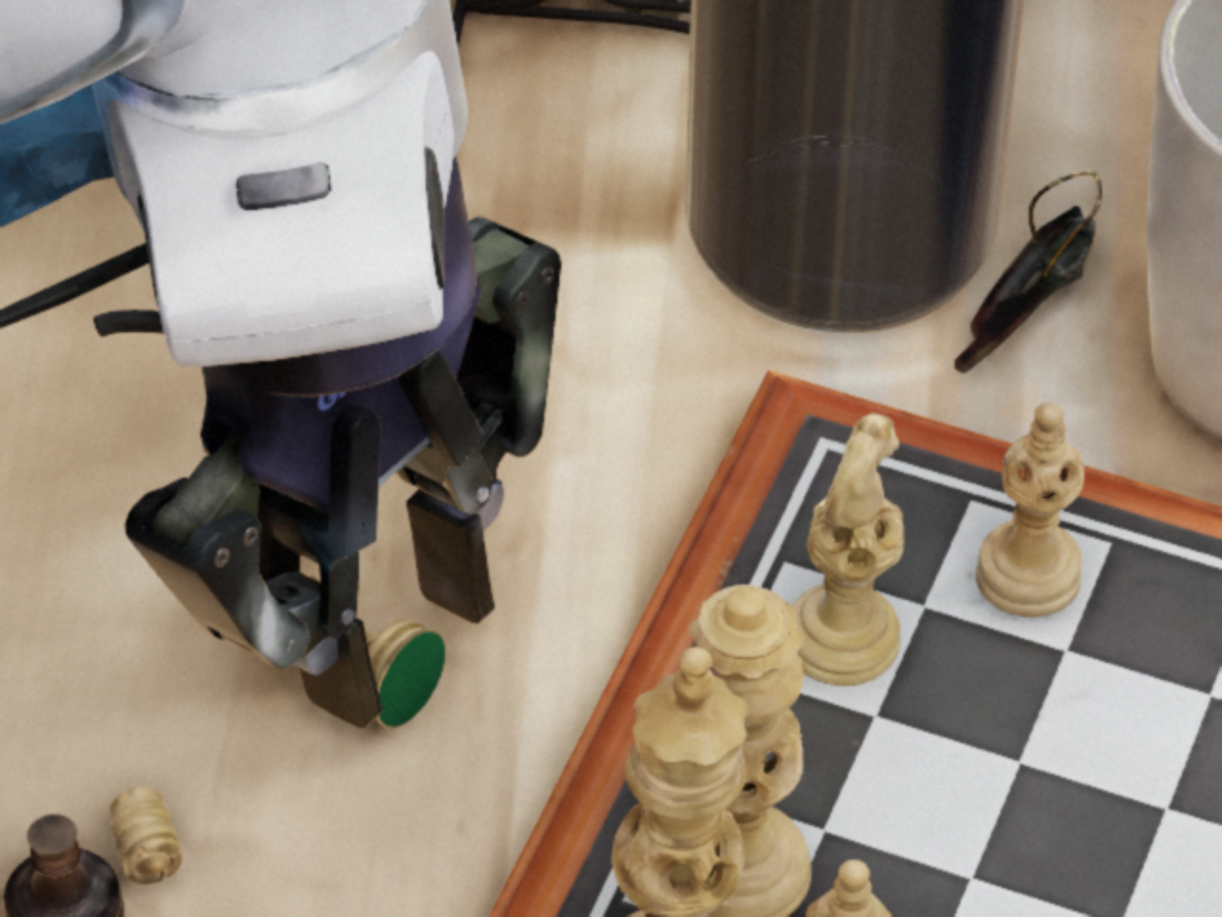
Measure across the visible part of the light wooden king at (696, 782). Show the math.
Actual size ≈ 2.7 cm
Edges: (626, 781), (744, 784)
Size in the image = √((744 - 626)² + (784 - 781)²) = 118 px
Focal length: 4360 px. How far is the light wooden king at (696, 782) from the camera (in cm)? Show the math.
Depth = focal length · actual size / size in the image = 4360 · 2.7 / 118 = 99.8 cm
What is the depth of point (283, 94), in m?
0.98
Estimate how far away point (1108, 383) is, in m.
1.25
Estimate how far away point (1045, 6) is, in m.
1.35
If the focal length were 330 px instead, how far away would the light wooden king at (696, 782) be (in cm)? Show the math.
Depth = focal length · actual size / size in the image = 330 · 2.7 / 118 = 7.6 cm
